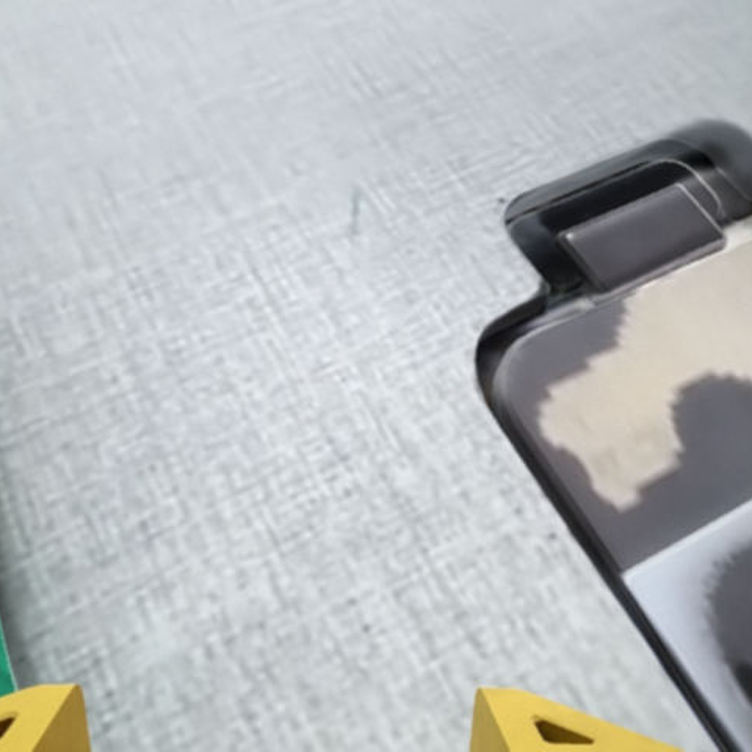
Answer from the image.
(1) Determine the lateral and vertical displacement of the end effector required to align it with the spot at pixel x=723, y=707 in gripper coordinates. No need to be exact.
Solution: Right: 0.09m, then down: 0.06m
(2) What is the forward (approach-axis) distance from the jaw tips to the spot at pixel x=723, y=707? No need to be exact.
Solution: 0.06m
